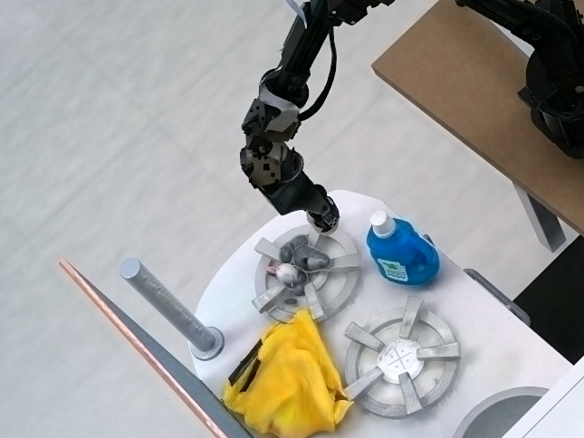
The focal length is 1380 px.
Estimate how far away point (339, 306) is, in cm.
155.8
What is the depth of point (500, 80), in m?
1.52
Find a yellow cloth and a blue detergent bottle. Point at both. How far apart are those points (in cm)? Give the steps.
Yellow cloth: at (279, 375), depth ≈ 149.3 cm
Blue detergent bottle: at (403, 254), depth ≈ 148.0 cm
Offset in the image plane ≈ 18.7 cm
Depth offset = 149.3 - 148.0 = 1.3 cm
Straight-line distance = sqrt(offset in the image plane^2 + depth offset^2) = sqrt(18.7^2 + 1.3^2) = 18.7 cm
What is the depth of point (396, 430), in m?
1.48
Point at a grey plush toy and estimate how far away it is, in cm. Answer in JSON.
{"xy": [302, 252], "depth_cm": 156.8}
